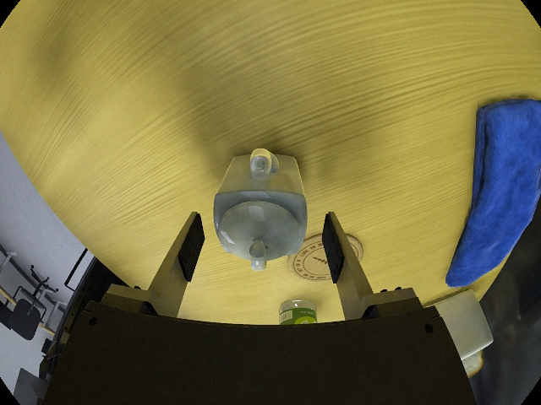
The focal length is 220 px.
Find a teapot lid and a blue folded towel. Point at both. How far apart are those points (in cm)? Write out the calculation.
Teapot lid: at (265, 236), depth ≈ 14.2 cm
Blue folded towel: at (508, 196), depth ≈ 17.4 cm
Offset in the image plane ≈ 32.5 cm
Depth offset = 17.4 − 14.2 = 3.2 cm
Distance = √(offset in the image plane² + depth offset²) = √(32.5² + 3.2²) = 32.7 cm
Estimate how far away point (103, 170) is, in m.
0.195
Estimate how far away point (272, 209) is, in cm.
13.3
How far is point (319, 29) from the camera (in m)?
0.124
